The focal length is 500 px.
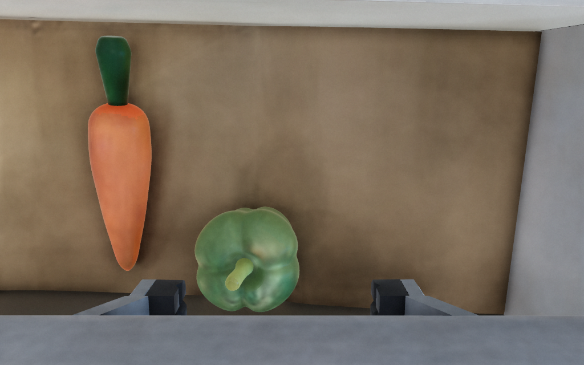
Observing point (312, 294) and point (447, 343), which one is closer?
point (447, 343)

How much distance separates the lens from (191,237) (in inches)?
10.81

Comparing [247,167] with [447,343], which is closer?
[447,343]

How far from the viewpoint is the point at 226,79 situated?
0.255 m

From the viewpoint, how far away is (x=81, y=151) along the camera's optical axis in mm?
265

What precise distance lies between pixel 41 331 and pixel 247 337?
0.049m

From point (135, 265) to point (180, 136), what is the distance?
78 millimetres

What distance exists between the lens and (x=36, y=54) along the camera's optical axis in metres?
0.254

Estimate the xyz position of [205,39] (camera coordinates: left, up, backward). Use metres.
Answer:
(0.044, 0.072, -0.251)

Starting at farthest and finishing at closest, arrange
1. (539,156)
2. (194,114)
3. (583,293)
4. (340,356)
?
(194,114) → (539,156) → (583,293) → (340,356)

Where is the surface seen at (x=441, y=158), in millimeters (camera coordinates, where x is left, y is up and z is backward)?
(-76, 12, -252)

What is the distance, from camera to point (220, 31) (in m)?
0.250

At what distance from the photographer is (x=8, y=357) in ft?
0.348

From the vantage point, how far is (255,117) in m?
0.259

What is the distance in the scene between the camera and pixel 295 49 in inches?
9.73

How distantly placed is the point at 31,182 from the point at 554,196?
0.863 ft
